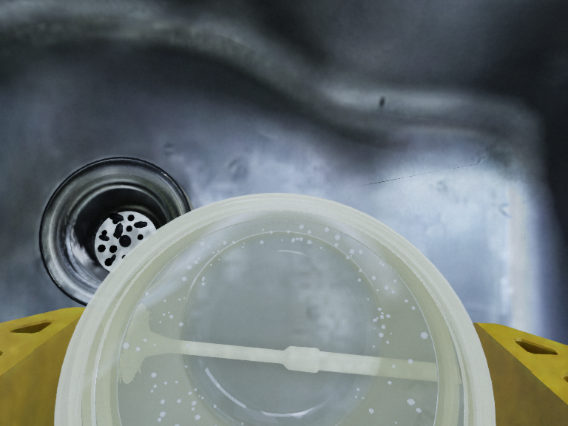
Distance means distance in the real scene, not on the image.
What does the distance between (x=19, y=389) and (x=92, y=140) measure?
0.289 meters

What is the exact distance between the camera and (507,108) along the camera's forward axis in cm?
31.3

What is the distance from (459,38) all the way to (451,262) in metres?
0.158

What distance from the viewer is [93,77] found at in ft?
1.086

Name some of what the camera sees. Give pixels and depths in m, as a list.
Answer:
- sink drain strainer [118, 202]: 0.351 m

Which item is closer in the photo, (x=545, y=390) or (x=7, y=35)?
(x=545, y=390)

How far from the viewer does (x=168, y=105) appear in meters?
0.332

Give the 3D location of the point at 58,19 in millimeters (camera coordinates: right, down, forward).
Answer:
(-168, -144, 325)

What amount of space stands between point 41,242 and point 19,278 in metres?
0.028

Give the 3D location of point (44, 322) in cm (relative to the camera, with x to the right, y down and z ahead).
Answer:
(-4.6, 2.1, 8.3)

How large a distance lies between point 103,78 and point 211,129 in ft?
0.298

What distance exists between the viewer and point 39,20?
322mm

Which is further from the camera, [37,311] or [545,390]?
[37,311]

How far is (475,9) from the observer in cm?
22.6

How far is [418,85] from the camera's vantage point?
30.1cm

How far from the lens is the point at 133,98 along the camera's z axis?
33.1 centimetres

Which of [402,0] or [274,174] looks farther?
[274,174]

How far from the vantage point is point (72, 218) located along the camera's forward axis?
12.68 inches
